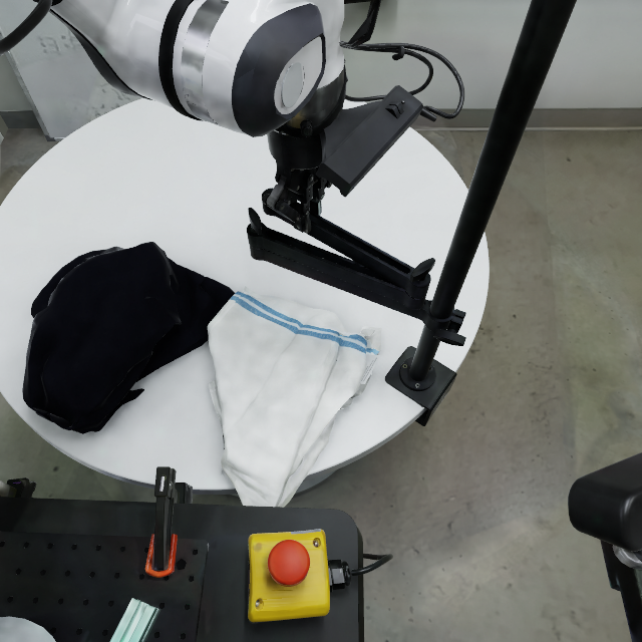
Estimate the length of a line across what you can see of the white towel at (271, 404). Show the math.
Physical size ≈ 31.2 cm
Edge pixels: (240, 500), (305, 306)
Apparent size = √((305 − 240)² + (500 − 306)²) = 205 px
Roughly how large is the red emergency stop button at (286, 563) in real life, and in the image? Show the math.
Physical size ≈ 3.7 cm
Edge pixels: (268, 563), (309, 563)
Apparent size = 309 − 268 = 41 px
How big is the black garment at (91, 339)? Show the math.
Physical size ≈ 30.7 cm
Edge pixels: (23, 397), (180, 265)
Apparent size = √((180 − 23)² + (397 − 265)²) = 205 px
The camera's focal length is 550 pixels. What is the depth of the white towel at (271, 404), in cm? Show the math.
Distance from the camera = focal length × physical size / apparent size = 550 × 31.2 / 205 = 83.7 cm
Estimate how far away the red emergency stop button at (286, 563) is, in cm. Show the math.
Distance from the camera = focal length × physical size / apparent size = 550 × 3.7 / 41 = 49.6 cm
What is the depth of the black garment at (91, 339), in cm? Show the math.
Distance from the camera = focal length × physical size / apparent size = 550 × 30.7 / 205 = 82.4 cm
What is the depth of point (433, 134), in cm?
218.0
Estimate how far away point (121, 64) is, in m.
0.42
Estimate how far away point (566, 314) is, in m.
1.74
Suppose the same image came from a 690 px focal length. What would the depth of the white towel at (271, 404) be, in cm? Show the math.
Distance from the camera = focal length × physical size / apparent size = 690 × 31.2 / 205 = 105.0 cm
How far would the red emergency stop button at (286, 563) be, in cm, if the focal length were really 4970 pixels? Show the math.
Distance from the camera = focal length × physical size / apparent size = 4970 × 3.7 / 41 = 448.5 cm
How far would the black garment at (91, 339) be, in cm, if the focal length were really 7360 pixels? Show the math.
Distance from the camera = focal length × physical size / apparent size = 7360 × 30.7 / 205 = 1102.2 cm
